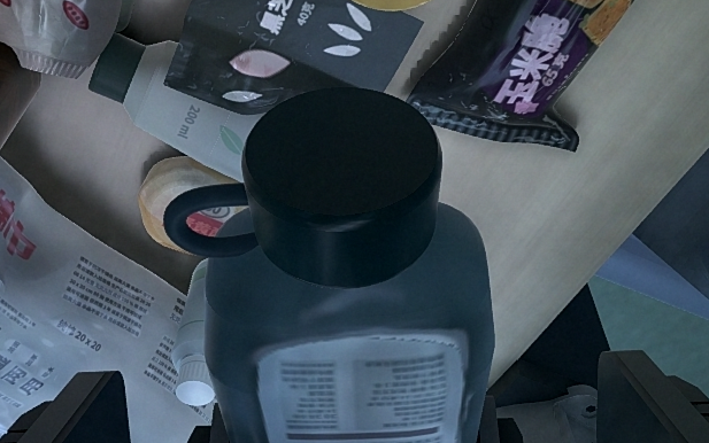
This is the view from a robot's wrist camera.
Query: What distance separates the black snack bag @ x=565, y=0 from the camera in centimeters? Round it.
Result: Estimated at 39cm.
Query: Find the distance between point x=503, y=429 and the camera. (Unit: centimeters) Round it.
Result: Around 22cm.
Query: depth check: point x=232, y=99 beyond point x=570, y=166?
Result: no
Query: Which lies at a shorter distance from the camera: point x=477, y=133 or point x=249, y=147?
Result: Closer: point x=249, y=147
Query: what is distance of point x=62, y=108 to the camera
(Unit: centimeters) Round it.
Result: Point x=62, y=108 sits about 47cm away.
